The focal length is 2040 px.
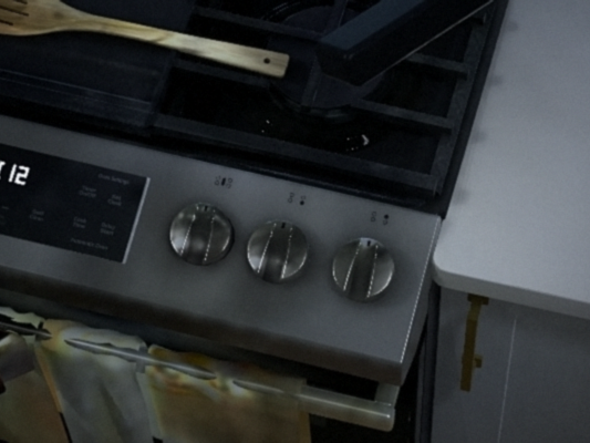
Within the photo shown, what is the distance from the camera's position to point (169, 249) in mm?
1754

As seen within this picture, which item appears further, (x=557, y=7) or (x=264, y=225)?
(x=557, y=7)

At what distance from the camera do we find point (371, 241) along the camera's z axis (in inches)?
67.38

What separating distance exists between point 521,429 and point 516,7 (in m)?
0.452

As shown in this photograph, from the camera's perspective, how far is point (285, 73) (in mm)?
1823

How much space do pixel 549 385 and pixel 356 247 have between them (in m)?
0.340

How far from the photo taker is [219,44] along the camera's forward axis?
1.815 meters

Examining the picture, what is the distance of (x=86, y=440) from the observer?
203.7cm

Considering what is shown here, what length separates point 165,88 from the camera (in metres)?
1.798

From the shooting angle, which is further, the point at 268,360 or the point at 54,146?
the point at 268,360

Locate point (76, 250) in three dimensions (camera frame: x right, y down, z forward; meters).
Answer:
(-0.189, 0.025, 1.762)

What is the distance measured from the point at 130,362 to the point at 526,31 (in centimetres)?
46.9

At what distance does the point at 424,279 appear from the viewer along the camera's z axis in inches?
67.92

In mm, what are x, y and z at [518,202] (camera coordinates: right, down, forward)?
(193, -17, 1755)

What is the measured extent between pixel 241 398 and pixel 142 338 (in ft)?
0.505

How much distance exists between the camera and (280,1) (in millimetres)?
1896
